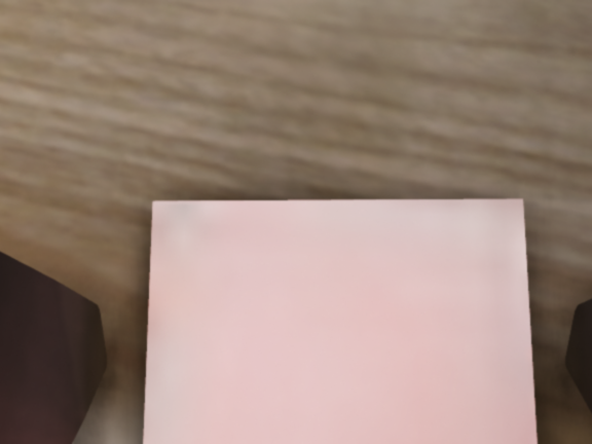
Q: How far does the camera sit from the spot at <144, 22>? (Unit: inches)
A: About 5.0 inches.
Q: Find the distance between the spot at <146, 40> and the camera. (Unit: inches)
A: About 5.0 inches.
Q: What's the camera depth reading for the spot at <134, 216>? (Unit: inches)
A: About 4.7 inches.
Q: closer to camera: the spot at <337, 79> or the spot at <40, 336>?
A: The spot at <40, 336>.
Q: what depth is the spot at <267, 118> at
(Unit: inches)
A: About 4.8 inches.
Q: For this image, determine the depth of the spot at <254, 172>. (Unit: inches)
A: About 4.8 inches.
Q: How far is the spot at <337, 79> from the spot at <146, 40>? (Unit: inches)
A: About 1.4 inches.
